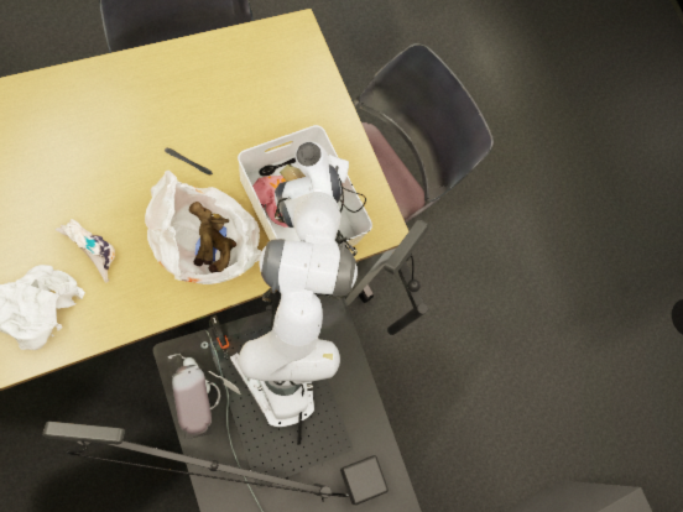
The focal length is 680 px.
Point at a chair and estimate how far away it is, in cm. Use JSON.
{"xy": [406, 83], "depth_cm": 238.1}
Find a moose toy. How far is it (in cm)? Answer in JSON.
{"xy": [207, 241], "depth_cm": 203.5}
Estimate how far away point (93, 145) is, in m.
2.106
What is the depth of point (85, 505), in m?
2.750
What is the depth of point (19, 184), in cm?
202.2
